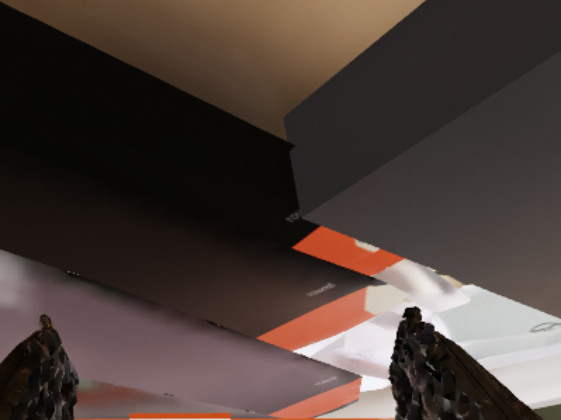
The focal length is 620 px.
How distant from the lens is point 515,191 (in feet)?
0.640

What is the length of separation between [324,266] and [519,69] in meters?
0.087

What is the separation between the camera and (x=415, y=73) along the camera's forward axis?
0.175 m

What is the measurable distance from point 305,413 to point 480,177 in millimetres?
152

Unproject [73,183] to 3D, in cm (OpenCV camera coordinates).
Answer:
(-5.4, -0.7, 15.7)

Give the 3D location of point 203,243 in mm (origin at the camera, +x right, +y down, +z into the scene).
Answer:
(-24, 11, 189)

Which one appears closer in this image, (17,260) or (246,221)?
(17,260)

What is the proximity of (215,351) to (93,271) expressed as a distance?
0.163 ft

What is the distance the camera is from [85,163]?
0.171 meters

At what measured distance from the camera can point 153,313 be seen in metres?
0.173

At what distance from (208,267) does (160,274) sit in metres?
0.016

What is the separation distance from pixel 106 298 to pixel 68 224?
0.086 ft

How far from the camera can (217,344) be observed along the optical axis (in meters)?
0.201

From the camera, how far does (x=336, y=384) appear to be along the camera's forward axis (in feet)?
0.857

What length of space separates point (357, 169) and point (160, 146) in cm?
5.6

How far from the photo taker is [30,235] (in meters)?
0.172

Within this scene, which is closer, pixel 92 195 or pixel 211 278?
pixel 92 195

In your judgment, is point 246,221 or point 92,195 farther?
point 246,221

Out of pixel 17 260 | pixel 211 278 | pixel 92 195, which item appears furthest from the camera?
pixel 211 278

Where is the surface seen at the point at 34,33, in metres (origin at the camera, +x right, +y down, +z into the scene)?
(-0.060, -0.043, 0.149)

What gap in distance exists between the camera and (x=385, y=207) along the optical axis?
0.192 meters

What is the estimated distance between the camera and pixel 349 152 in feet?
0.602

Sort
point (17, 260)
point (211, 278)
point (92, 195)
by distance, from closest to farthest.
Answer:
point (17, 260), point (92, 195), point (211, 278)
